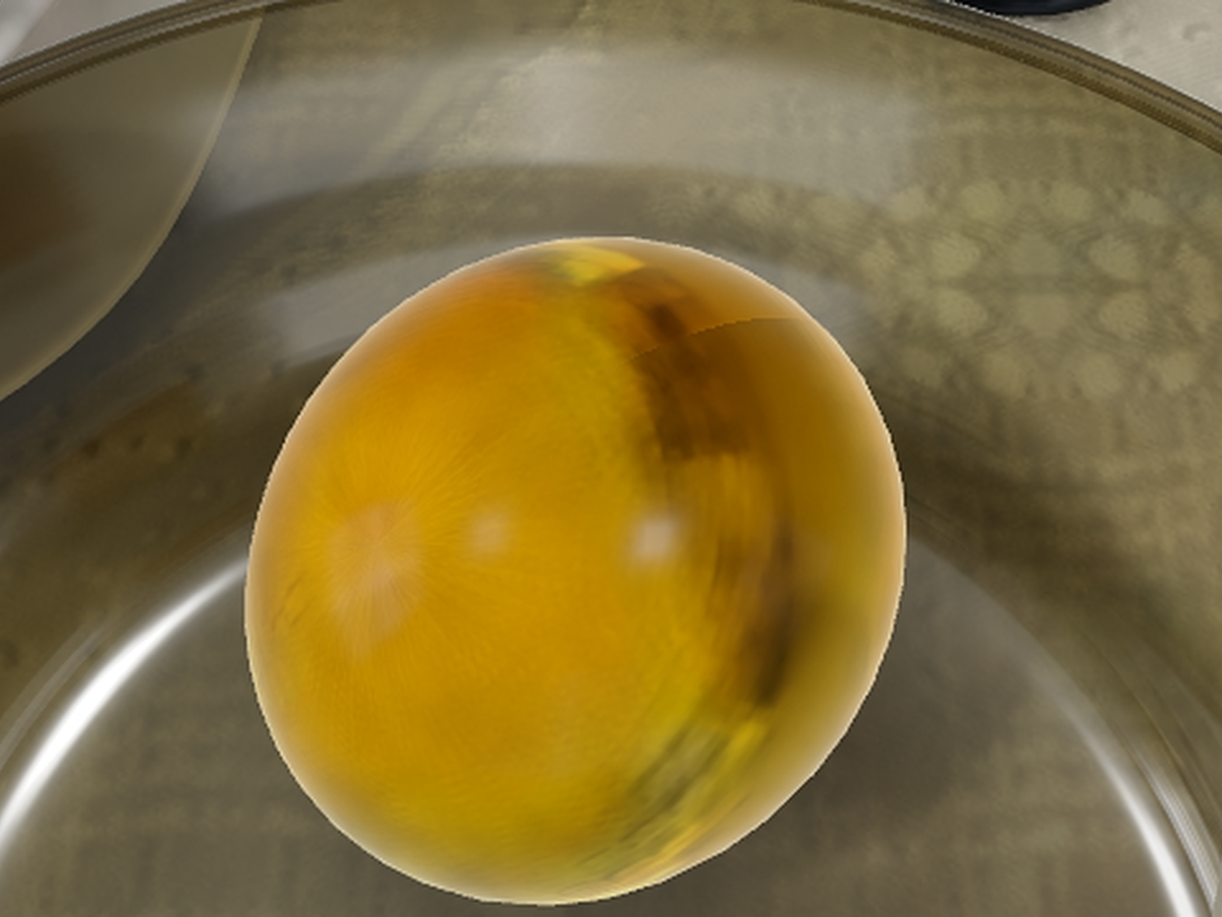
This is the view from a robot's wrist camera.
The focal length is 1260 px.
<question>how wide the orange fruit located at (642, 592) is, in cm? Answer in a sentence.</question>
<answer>A grasp on the orange fruit located at (642, 592) requires a jaw opening of about 7.4cm.</answer>
